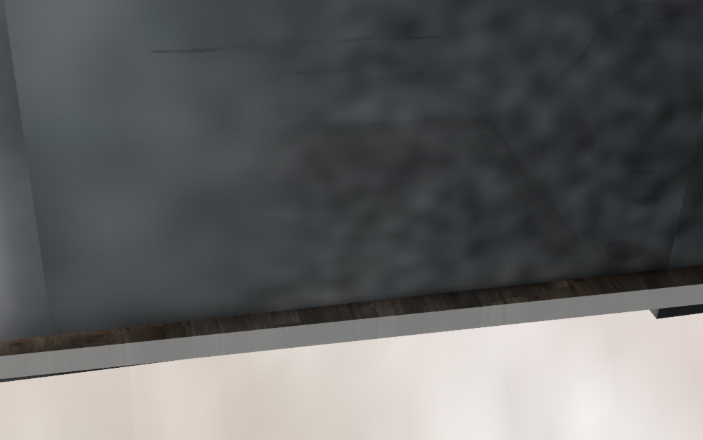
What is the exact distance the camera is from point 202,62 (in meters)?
3.534

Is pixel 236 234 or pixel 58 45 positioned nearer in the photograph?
pixel 58 45

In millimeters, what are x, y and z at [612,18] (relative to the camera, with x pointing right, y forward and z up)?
(888, 3793, 687)

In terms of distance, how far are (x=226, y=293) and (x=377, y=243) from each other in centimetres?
57.7

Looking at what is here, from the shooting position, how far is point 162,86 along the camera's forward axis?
3.545 metres

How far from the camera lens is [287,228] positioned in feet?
12.946

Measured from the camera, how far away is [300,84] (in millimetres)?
3654

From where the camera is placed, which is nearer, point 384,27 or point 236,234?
point 384,27

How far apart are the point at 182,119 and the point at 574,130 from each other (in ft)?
4.606

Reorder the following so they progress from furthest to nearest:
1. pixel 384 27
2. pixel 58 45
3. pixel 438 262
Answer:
pixel 438 262, pixel 384 27, pixel 58 45

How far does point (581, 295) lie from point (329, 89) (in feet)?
4.412

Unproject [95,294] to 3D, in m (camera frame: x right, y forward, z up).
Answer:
(-0.901, 3.907, -0.262)

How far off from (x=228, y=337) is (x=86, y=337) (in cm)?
50.5

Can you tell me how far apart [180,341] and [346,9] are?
1329 millimetres

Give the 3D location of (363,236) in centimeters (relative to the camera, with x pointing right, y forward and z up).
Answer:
(4.4, 404.0, -5.9)

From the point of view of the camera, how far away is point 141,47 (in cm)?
345.8

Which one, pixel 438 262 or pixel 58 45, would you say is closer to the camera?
pixel 58 45

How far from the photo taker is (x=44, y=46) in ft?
11.108

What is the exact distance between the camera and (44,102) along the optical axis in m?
3.483

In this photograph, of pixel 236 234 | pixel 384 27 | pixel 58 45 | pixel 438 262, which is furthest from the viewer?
pixel 438 262

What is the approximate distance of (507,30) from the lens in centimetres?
372.6

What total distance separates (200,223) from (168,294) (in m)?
0.312

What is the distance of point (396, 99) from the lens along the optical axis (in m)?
3.768
